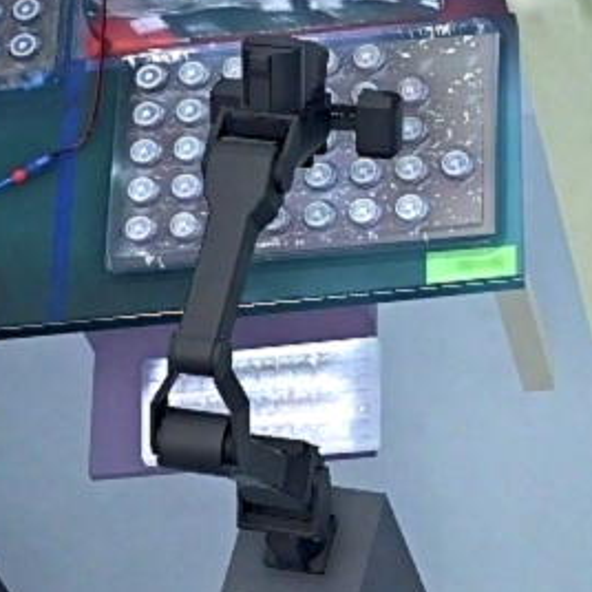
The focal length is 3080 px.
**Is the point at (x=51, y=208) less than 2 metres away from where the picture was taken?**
nope

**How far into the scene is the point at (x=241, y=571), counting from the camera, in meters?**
3.09 metres

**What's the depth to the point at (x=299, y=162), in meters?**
2.85 metres

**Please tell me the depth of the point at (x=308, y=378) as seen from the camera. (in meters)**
3.26 metres

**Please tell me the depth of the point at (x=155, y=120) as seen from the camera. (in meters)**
3.35 metres

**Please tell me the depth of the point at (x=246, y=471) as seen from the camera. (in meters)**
2.83 metres

